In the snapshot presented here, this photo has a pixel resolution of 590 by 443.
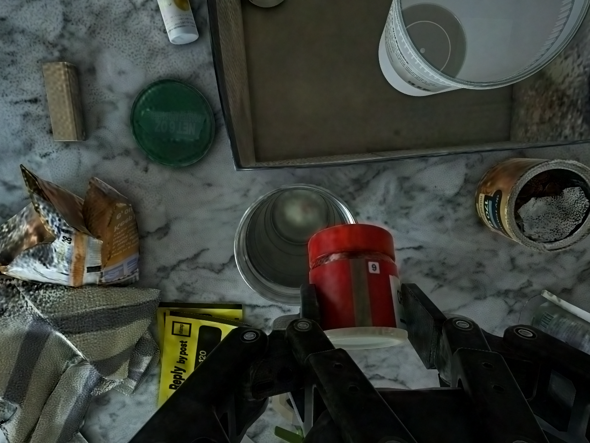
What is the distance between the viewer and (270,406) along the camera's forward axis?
43.3 centimetres

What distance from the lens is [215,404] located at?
8.4 cm

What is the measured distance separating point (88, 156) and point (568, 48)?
46.0cm

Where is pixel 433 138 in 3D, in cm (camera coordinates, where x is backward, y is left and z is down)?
(-35.5, -14.4, -8.7)

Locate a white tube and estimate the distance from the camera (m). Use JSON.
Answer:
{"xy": [183, 20], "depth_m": 0.316}

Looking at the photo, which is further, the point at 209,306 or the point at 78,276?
the point at 209,306

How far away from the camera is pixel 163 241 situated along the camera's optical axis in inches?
15.38

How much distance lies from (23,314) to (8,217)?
11.9cm

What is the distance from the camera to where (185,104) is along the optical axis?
351 mm

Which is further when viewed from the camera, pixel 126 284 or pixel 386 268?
pixel 126 284

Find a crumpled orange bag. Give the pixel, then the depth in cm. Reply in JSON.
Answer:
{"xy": [34, 243], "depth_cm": 35.3}

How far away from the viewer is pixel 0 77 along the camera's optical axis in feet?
1.172

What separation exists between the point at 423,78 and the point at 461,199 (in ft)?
0.551

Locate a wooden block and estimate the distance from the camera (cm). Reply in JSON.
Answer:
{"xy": [62, 111], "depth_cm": 34.8}

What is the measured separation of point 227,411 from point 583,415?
0.326ft

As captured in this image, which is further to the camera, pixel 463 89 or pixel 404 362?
pixel 404 362

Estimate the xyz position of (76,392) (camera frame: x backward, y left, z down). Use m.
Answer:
(-0.393, 0.252, 0.197)

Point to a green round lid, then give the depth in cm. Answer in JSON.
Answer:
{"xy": [185, 131], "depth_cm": 35.7}

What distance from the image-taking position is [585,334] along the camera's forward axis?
32.4 centimetres

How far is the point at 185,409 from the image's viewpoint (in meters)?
0.081

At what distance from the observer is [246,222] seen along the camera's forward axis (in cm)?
27.0
